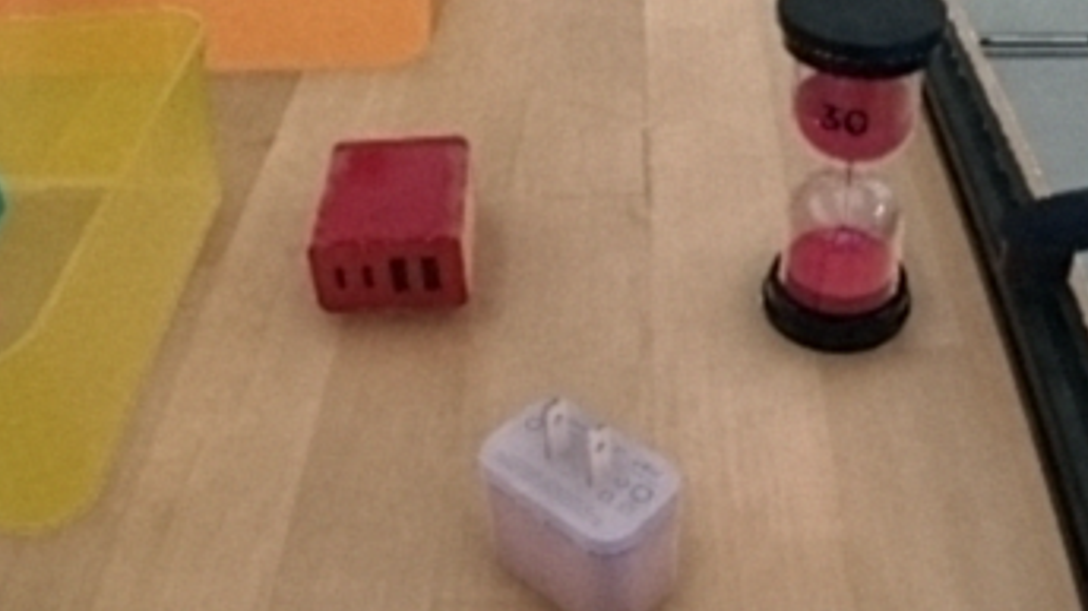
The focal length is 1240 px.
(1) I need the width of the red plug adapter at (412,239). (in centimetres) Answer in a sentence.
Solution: Side to side, the width of the red plug adapter at (412,239) is about 4.8 cm.
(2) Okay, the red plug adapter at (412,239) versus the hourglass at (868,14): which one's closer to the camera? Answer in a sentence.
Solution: For the red plug adapter at (412,239) versus the hourglass at (868,14), closer to the camera is the hourglass.
